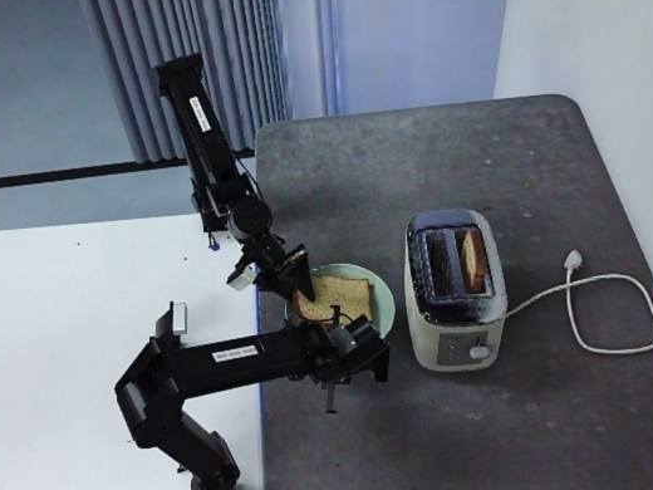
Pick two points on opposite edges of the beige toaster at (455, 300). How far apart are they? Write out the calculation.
Actual span ≈ 29.1 cm
Edge pixels: (448, 209), (462, 371)
Apparent span = √((462 - 448)² + (371 - 209)²) = 163 px
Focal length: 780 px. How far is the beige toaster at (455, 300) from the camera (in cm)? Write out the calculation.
Depth = focal length × actual span / apparent span = 780 × 29.1 / 163 = 139.3 cm
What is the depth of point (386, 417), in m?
1.376
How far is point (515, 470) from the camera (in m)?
1.295
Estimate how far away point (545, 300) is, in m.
1.500
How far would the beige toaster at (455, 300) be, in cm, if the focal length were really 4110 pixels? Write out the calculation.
Depth = focal length × actual span / apparent span = 4110 × 29.1 / 163 = 733.7 cm
